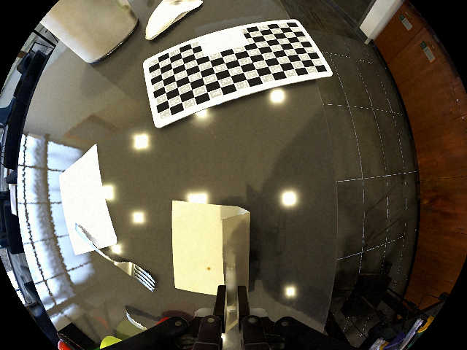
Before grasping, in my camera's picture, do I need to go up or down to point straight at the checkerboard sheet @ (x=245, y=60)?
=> up
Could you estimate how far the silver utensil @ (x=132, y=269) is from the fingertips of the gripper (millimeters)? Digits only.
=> 180
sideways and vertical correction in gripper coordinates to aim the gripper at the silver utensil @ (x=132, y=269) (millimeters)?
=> 153 to the left / 45 down
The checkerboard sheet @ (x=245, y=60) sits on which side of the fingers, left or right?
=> right
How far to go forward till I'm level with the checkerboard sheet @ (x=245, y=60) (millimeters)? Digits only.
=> 81
